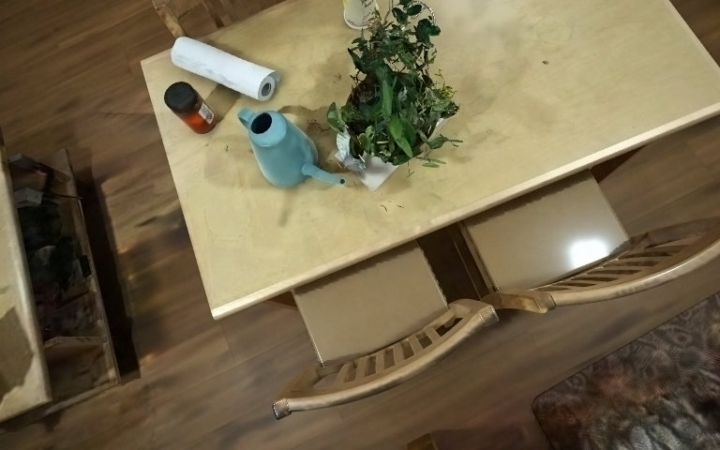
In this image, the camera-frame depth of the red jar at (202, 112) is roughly 1.03 m.
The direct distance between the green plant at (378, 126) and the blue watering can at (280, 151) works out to 0.21 m.
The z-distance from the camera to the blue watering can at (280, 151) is 0.90 m.
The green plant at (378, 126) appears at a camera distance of 0.86 m.
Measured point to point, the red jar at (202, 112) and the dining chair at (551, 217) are 0.99 m apart.
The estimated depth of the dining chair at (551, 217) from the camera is 1.24 m.
